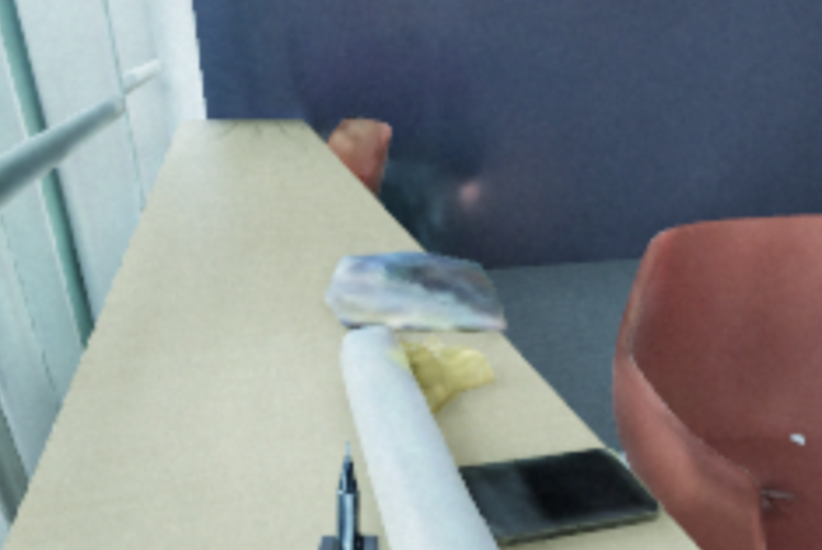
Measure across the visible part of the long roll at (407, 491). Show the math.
True size ~ 6.1 cm
Endpoints: (378, 506), (457, 466)
Size in pixels = sqrt((457 - 378)**2 + (506 - 466)**2) = 89 px
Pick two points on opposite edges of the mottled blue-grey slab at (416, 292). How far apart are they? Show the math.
True size ~ 22.3 cm
Endpoints: (326, 292), (495, 292)
Size in pixels = 495 - 326 = 169 px
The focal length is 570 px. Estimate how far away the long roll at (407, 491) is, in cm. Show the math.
Distance = focal length * true size / size in pixels = 570 * 6.1 / 89 = 39.1 cm
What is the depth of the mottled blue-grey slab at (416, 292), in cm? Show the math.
Distance = focal length * true size / size in pixels = 570 * 22.3 / 169 = 75.2 cm
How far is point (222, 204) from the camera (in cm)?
112.5
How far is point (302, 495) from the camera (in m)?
0.426
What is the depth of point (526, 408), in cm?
53.3
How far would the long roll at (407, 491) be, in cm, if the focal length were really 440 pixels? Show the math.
Distance = focal length * true size / size in pixels = 440 * 6.1 / 89 = 30.2 cm
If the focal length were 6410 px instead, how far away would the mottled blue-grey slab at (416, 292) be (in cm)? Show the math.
Distance = focal length * true size / size in pixels = 6410 * 22.3 / 169 = 845.8 cm
